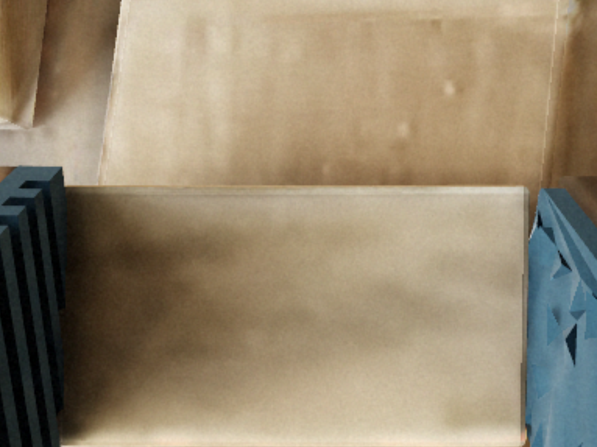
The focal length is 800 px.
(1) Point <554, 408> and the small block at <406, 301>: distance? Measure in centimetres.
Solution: 1.6 cm
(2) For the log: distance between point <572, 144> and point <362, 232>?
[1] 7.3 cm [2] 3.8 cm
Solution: 2
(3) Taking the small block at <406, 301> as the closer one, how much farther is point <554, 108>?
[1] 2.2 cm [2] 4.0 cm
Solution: 1
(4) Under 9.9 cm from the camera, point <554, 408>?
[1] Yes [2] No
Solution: 1
